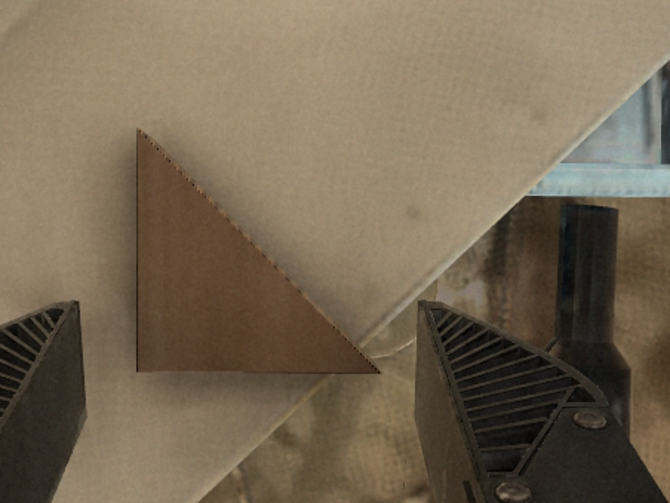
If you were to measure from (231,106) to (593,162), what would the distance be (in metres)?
0.099

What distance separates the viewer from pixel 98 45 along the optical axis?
210 millimetres

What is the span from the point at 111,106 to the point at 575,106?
106mm

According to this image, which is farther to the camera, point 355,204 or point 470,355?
point 355,204

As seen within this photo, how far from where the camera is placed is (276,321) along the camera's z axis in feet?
0.614

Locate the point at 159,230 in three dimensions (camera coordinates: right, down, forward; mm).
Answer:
(-36, -4, 186)

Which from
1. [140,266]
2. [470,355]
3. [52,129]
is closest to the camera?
[470,355]

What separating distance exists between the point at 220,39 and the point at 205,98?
0.014 meters

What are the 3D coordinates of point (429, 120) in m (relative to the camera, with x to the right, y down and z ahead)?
(0.022, -0.030, 0.213)

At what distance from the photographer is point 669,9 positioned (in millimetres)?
215

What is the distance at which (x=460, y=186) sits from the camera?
0.213 m

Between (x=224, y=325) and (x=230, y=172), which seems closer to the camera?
(x=224, y=325)

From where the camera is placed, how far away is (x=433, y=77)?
213 millimetres

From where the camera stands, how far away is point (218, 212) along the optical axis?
18.6cm

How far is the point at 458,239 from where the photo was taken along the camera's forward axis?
0.213 meters

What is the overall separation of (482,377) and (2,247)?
0.117m

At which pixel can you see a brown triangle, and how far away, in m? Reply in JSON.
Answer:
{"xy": [208, 288], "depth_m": 0.186}

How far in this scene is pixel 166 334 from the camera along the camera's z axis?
0.186 metres
